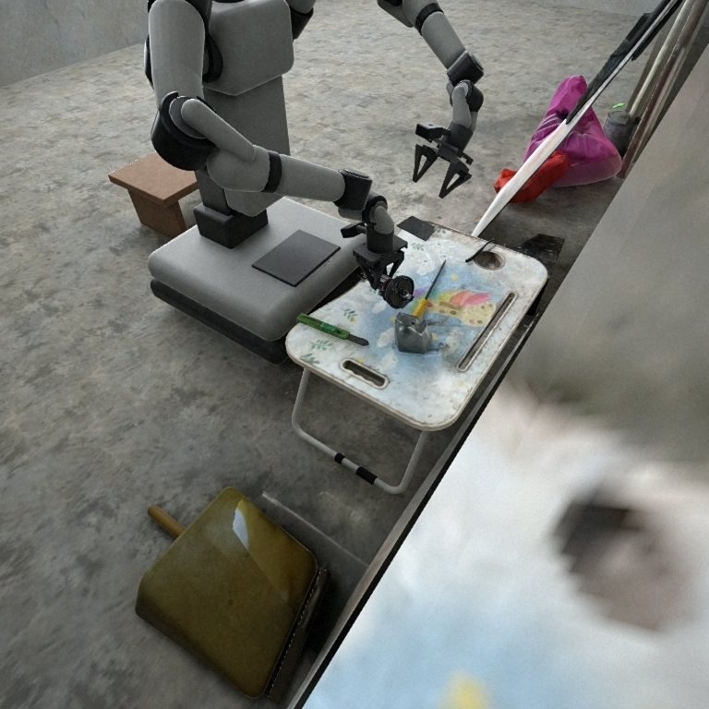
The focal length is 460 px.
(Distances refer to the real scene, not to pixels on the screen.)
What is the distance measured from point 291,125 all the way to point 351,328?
1.659 meters

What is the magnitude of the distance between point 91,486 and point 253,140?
0.837 metres

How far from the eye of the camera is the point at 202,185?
119.8 cm

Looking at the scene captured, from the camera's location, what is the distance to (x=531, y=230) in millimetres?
1669

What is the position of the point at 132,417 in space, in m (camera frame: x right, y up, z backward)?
(-0.548, -0.156, -1.146)

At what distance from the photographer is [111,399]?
1183mm

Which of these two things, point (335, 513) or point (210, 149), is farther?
point (335, 513)

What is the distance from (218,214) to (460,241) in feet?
2.102

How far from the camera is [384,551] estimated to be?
0.908 meters

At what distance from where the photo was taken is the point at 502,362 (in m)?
1.262

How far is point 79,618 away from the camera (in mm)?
858

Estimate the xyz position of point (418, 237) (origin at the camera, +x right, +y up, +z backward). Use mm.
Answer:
(169, 308, -1223)

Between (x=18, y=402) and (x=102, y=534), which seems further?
(x=18, y=402)

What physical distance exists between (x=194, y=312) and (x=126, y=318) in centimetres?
27.0

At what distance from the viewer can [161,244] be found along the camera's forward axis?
1.617 m

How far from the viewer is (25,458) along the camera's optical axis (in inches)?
42.25

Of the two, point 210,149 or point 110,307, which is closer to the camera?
point 210,149
